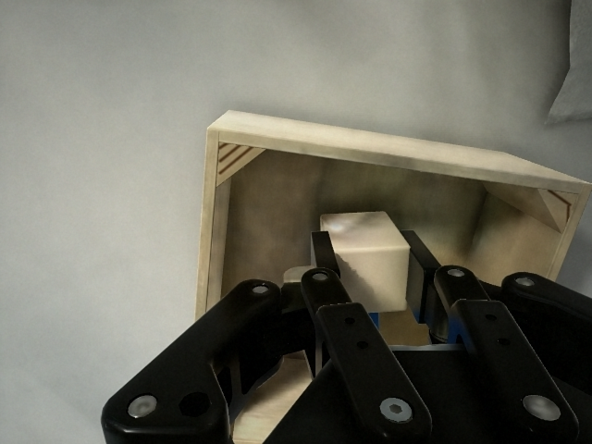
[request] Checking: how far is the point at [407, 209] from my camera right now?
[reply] About 20.1 cm
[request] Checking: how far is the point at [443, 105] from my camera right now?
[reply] About 18.9 cm
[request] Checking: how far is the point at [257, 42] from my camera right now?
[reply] About 17.7 cm
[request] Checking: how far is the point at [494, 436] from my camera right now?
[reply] About 7.4 cm
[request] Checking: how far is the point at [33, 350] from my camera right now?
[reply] About 22.5 cm
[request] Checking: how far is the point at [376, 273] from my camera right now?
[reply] About 15.3 cm
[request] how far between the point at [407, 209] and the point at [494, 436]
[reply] About 13.6 cm
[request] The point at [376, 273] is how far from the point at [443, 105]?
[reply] About 8.9 cm
